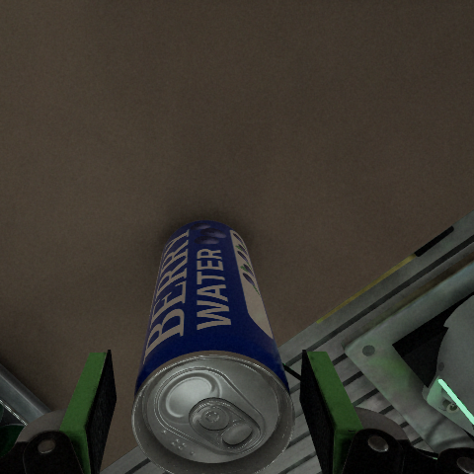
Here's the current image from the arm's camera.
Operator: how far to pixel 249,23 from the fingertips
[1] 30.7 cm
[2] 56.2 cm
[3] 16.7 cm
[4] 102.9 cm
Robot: 3
